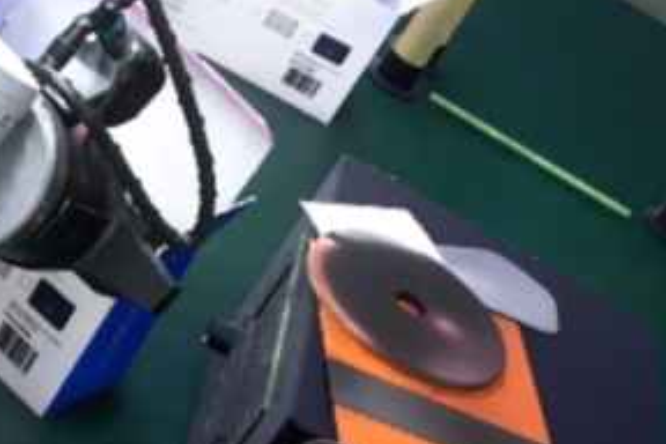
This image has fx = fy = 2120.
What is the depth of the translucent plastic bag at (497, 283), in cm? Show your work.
Physical size ≈ 7.2 cm
Edge pixels: (450, 245), (557, 330)
Apparent size = √((557 − 450)² + (330 − 245)²) = 137 px
Depth = focal length × physical size ÷ apparent size = 2120 × 7.2 ÷ 137 = 111.4 cm
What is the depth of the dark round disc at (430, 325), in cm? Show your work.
Physical size ≈ 11.1 cm
Edge pixels: (312, 247), (501, 373)
Apparent size = √((501 − 312)² + (373 − 247)²) = 227 px
Depth = focal length × physical size ÷ apparent size = 2120 × 11.1 ÷ 227 = 103.7 cm
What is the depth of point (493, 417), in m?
1.01
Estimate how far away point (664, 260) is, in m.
1.64
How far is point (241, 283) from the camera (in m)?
1.30
